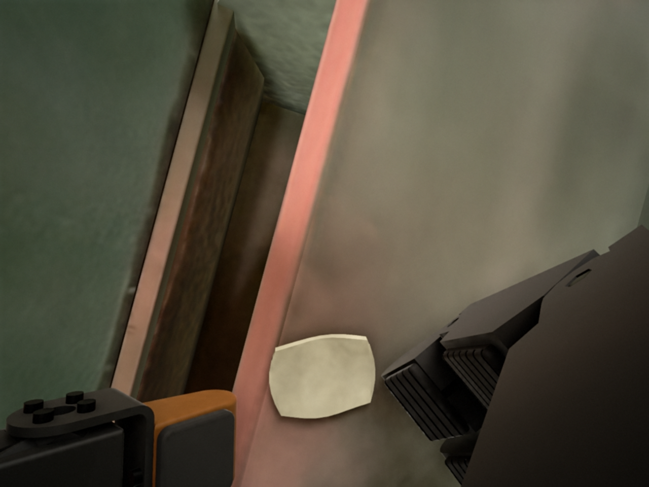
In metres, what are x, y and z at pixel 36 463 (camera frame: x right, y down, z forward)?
(-0.057, 0.044, 0.079)

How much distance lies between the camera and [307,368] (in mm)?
124

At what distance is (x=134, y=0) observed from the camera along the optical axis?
1.046 feet

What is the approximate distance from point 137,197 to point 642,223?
1.219 feet

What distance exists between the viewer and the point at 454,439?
126 millimetres

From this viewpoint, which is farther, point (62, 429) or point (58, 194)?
point (58, 194)

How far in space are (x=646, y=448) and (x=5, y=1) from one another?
34.2cm

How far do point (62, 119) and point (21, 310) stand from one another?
0.476 ft

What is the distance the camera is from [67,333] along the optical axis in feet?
1.11

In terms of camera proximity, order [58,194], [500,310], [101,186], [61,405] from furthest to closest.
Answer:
[101,186] > [58,194] > [61,405] > [500,310]

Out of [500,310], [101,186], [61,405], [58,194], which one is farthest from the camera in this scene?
[101,186]

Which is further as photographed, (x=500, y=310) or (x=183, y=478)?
(x=183, y=478)

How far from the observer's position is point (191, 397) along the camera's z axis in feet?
0.39

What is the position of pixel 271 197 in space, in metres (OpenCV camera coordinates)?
(-0.091, -0.079, 0.679)

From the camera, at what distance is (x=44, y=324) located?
318 mm

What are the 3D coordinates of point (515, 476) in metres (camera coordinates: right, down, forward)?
(0.012, 0.014, 0.025)

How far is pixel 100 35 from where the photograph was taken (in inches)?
11.83

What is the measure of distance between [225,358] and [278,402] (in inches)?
23.49

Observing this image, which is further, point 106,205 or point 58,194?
point 106,205

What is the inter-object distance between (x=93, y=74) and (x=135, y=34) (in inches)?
2.12

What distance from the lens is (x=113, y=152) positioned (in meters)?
0.34

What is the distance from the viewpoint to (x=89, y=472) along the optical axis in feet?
0.28

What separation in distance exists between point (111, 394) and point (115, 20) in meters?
0.32
